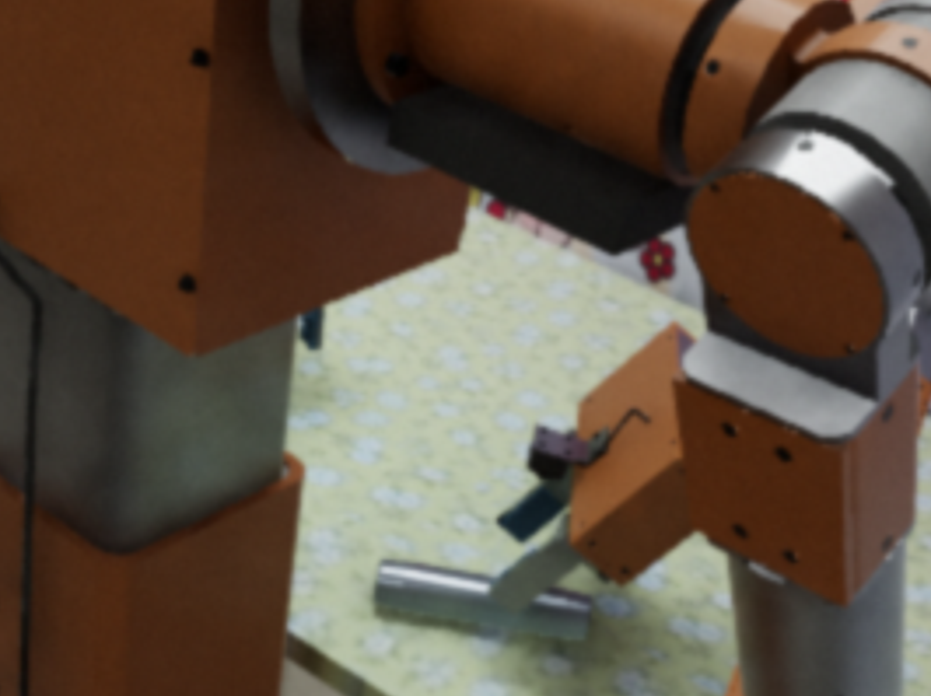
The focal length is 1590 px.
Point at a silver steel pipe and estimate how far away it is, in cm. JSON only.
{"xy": [474, 603], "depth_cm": 102.0}
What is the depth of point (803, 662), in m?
0.598
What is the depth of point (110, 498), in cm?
77.7
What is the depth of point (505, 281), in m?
1.451
